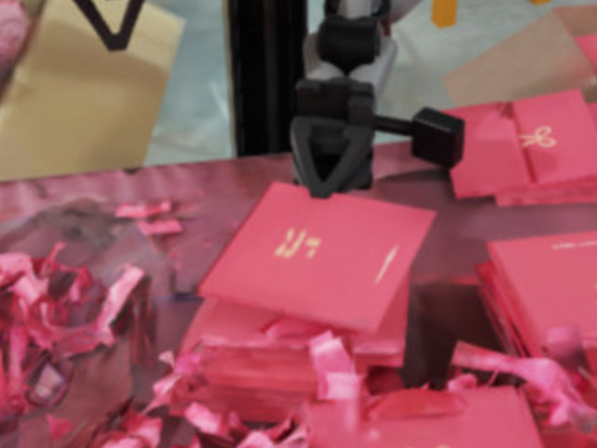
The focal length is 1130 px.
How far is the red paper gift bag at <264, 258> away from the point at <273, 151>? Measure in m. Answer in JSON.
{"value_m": 0.713}
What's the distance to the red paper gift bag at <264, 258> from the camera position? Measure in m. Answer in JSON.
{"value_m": 0.841}
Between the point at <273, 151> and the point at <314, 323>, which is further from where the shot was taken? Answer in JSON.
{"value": "point at <273, 151>"}
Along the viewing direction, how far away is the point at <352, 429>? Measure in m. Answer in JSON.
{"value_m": 0.695}
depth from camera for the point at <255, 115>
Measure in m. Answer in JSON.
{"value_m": 1.520}
